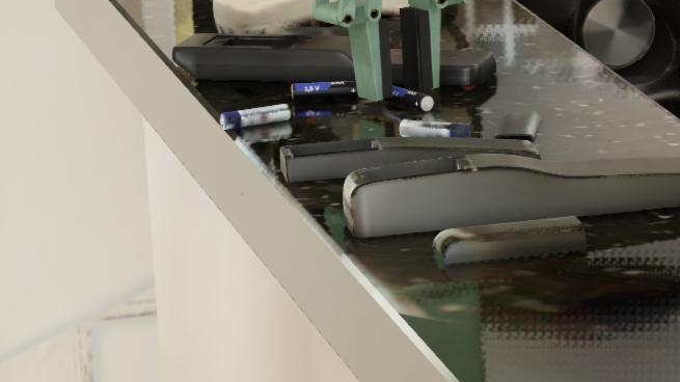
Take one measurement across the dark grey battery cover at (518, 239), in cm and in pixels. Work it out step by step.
Physical size ≈ 8.3 cm
Edge pixels: (432, 248), (585, 232)
Apparent size = sqrt((585 - 432)^2 + (248 - 232)^2) = 154 px
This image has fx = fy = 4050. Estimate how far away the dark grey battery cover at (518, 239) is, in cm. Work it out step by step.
Distance = focal length * physical size / apparent size = 4050 * 8.3 / 154 = 218.3 cm
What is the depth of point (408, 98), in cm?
251.5
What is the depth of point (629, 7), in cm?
301.5
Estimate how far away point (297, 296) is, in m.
2.324
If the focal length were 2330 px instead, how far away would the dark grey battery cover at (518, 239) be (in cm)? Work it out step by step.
Distance = focal length * physical size / apparent size = 2330 * 8.3 / 154 = 125.6 cm
